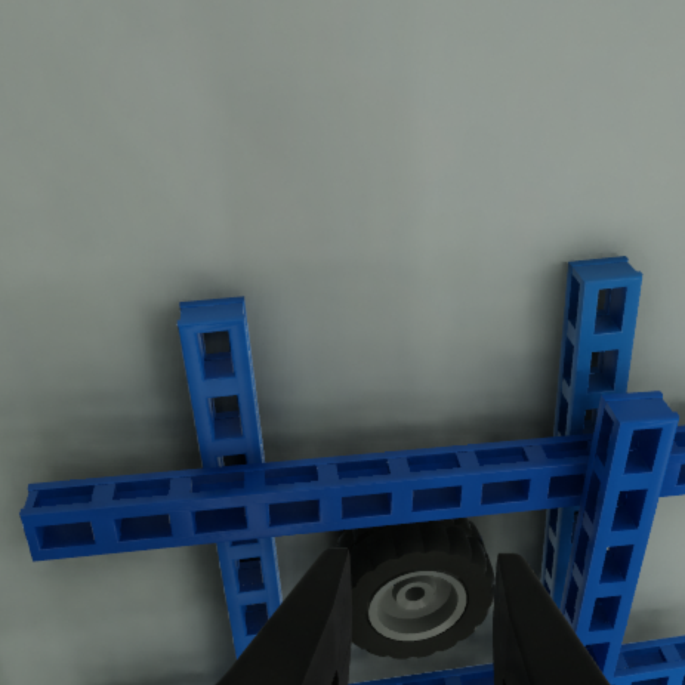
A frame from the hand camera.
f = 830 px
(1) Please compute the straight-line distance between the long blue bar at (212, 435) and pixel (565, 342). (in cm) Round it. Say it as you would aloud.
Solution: Six centimetres
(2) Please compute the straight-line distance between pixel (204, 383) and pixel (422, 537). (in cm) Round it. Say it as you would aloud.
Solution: Five centimetres
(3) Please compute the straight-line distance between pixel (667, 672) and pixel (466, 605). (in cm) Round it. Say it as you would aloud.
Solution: Five centimetres
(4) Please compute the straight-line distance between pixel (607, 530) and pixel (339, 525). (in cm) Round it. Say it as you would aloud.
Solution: Four centimetres
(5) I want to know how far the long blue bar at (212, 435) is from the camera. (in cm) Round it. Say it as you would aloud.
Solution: Thirteen centimetres
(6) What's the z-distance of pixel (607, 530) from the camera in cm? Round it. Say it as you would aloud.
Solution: Thirteen centimetres
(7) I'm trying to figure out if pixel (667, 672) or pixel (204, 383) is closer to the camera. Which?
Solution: Pixel (204, 383)
